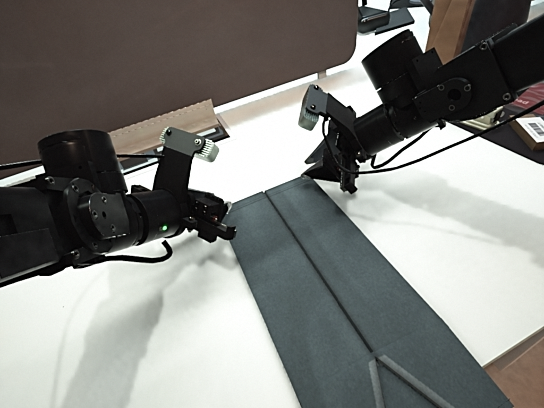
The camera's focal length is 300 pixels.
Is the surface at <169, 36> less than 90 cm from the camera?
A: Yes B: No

A

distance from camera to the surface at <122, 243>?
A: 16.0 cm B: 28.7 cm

B

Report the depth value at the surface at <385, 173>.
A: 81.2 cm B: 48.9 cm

B

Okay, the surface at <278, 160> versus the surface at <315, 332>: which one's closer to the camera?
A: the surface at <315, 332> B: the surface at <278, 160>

A

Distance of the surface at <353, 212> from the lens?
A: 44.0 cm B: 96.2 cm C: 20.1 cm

A

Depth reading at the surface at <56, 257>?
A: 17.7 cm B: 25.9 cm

A

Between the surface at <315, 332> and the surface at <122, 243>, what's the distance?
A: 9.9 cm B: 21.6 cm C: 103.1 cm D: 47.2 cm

B

